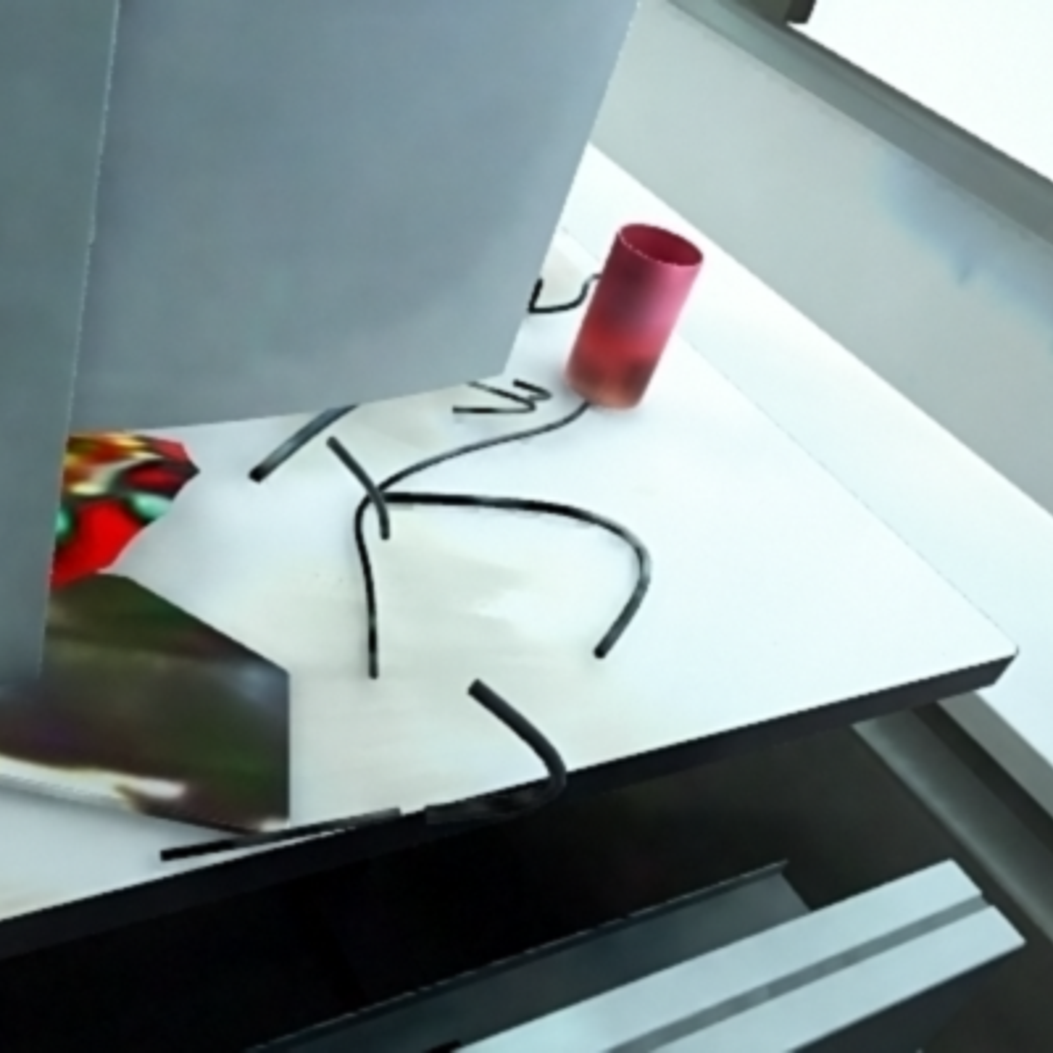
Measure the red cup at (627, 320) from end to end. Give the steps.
Actual size: about 13.2 cm
Opposite edges: (591, 402), (668, 229)
Size in the image = sqrt((668 - 591)^2 + (402 - 229)^2) = 189 px
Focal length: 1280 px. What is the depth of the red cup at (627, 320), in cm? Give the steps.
Distance from the camera = focal length * actual size / size in the image = 1280 * 13.2 / 189 = 89.4 cm
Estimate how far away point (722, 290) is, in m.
1.467
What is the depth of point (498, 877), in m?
1.448
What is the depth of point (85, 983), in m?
1.228
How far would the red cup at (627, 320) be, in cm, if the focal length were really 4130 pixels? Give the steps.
Distance from the camera = focal length * actual size / size in the image = 4130 * 13.2 / 189 = 288.4 cm
